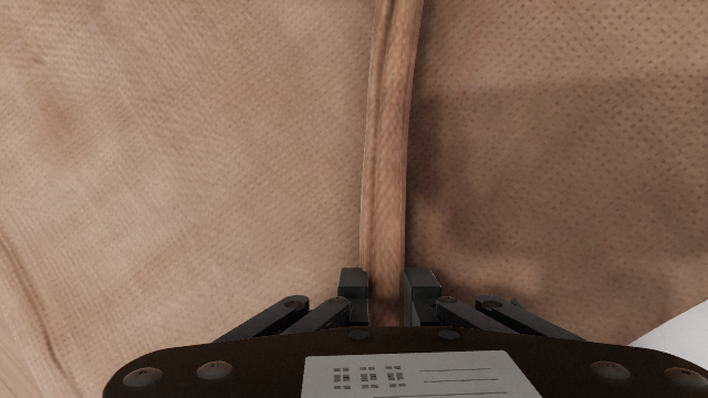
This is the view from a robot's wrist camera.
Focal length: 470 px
The distance of the surface at (631, 297) from the surface at (85, 300) is about 0.182 meters.
Looking at the surface at (631, 297) and the surface at (85, 300), the one further back is the surface at (85, 300).
Comparing the surface at (138, 352) and the surface at (584, 30), the more distant object is the surface at (138, 352).
The surface at (669, 208) and the surface at (138, 352) are 0.173 meters apart.
Looking through the camera, the surface at (395, 336) is about 0.082 meters away.
Checking the surface at (669, 208) against the surface at (492, 377), the one with less depth is the surface at (492, 377).
